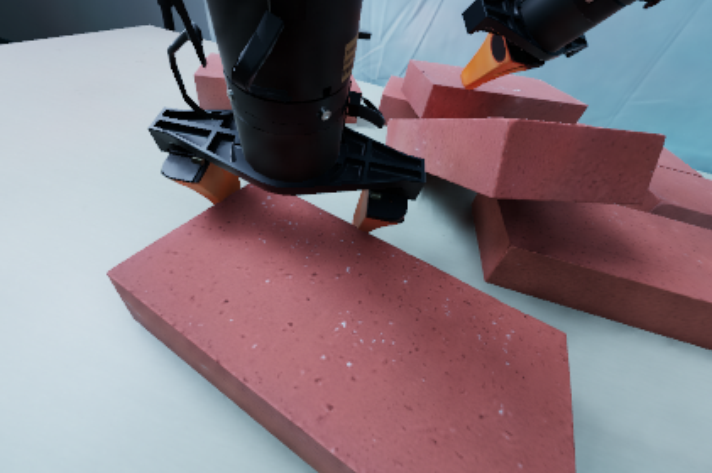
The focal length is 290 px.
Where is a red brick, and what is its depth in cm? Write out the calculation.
Pixel: (386, 375)
Endpoints: (141, 250), (576, 472)
Size in pixels = sqrt((576 - 141)^2 + (472 - 250)^2) = 488 px
True size: about 23.9 cm
Distance = focal length * true size / size in pixels = 290 * 23.9 / 488 = 14.2 cm
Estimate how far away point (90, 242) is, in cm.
22.6
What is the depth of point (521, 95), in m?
0.396
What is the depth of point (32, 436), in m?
0.140
